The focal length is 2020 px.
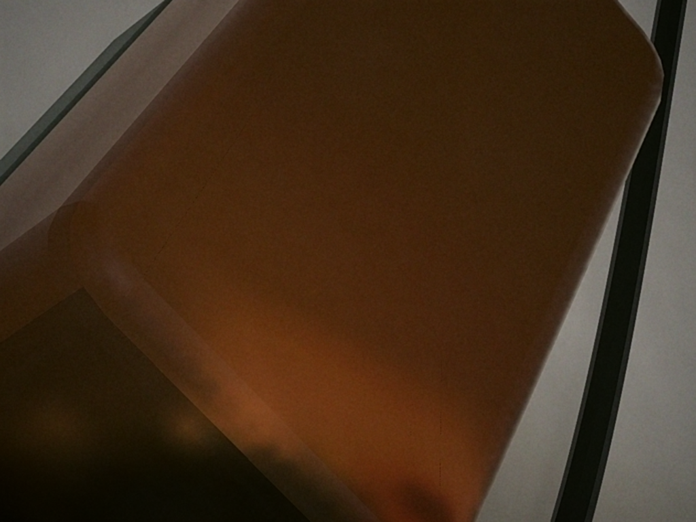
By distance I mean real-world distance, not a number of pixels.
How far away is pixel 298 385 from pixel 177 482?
24mm

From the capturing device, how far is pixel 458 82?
1.300 ft

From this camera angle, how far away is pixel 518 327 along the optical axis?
37.3 cm

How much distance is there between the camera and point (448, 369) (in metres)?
0.351

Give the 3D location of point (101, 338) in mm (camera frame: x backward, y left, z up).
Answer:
(-303, 37, -12)

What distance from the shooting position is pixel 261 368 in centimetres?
31.5

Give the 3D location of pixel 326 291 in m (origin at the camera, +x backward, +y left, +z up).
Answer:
(-0.336, 0.004, -0.005)

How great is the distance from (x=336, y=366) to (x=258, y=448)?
0.025m

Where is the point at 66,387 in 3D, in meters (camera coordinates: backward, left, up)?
(-0.311, 0.043, -0.019)

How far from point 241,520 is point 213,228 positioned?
0.046 meters

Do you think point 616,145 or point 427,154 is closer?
point 427,154

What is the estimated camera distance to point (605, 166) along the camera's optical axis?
0.424 metres

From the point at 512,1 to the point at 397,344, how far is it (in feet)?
0.367

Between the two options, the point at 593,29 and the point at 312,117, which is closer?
the point at 312,117

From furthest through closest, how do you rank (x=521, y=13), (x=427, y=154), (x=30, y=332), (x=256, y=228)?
(x=521, y=13)
(x=427, y=154)
(x=256, y=228)
(x=30, y=332)

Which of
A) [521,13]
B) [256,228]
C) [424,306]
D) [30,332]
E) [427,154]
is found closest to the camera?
[30,332]

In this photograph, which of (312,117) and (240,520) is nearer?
(240,520)

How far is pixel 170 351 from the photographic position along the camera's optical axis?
304 mm

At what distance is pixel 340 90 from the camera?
1.198ft

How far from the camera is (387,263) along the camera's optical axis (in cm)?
35.2

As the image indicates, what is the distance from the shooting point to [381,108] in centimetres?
37.2

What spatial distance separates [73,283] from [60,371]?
1.6 cm

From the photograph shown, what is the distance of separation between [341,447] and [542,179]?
0.102 m
